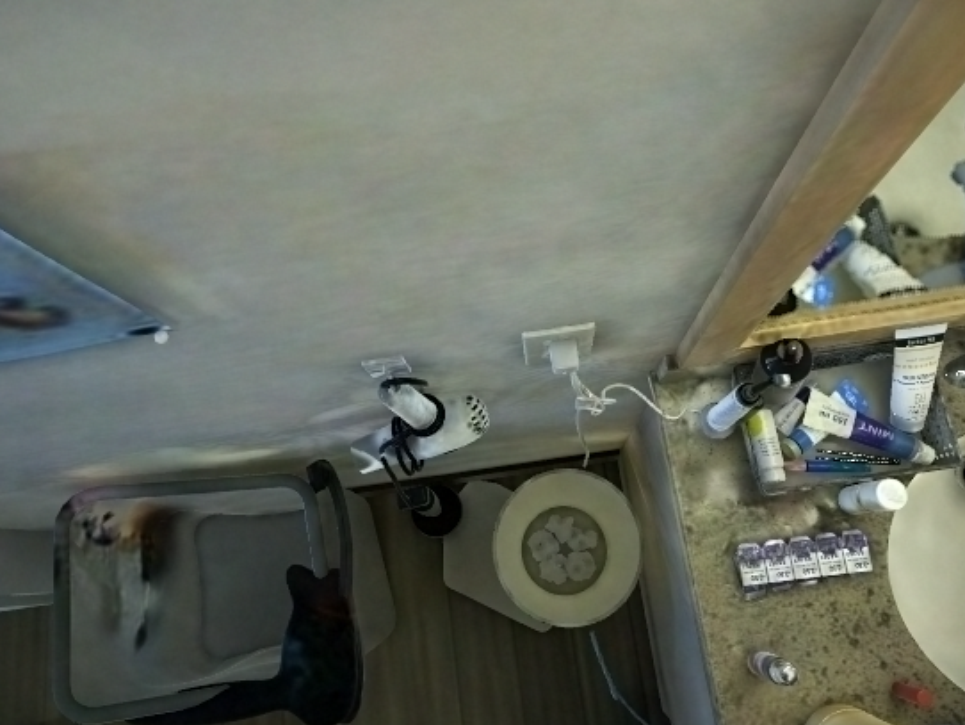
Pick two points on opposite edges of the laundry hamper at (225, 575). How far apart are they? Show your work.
Physical span ≈ 32.8 cm
Endpoints: (225, 477), (225, 723)
Span in pixels = 723 − 477 = 246 px
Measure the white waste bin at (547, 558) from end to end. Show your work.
Physical span ≈ 26.5 cm
Endpoints: (568, 468), (568, 627)
Span in pixels = 627 − 468 = 159 px
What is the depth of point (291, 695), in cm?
110.7
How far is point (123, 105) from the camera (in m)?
0.35
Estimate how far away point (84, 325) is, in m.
0.58
